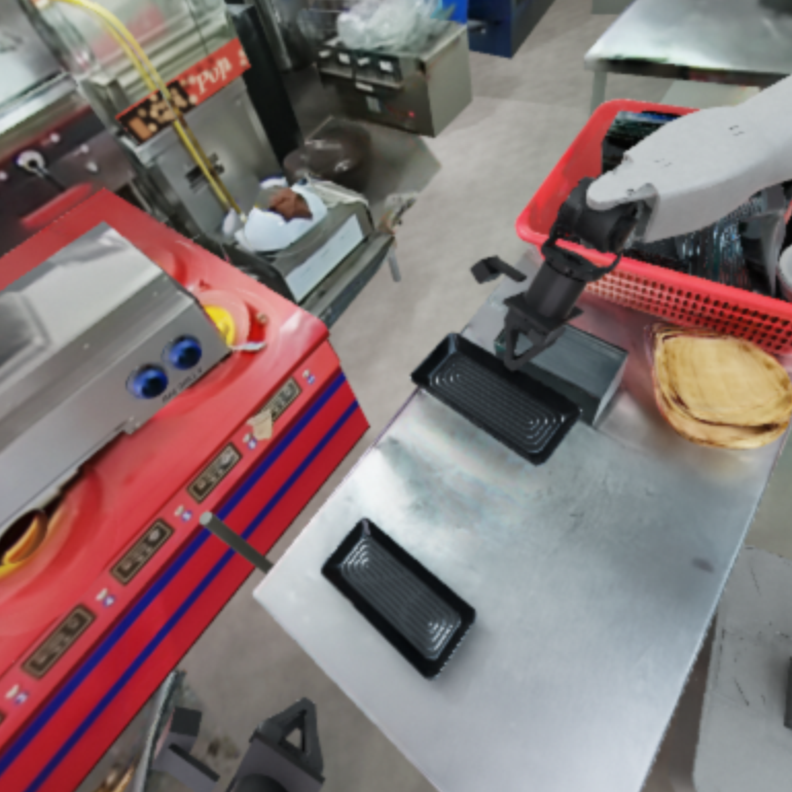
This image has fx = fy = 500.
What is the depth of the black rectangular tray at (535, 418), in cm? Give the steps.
True size: about 21.0 cm
Opposite edges: (432, 349), (563, 439)
Size in pixels = sqrt((563 - 432)^2 + (439 - 349)^2) = 159 px
Depth = focal length * true size / size in pixels = 500 * 21.0 / 159 = 66.0 cm
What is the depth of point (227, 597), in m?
1.360
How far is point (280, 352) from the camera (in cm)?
109.1
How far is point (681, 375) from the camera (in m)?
0.774
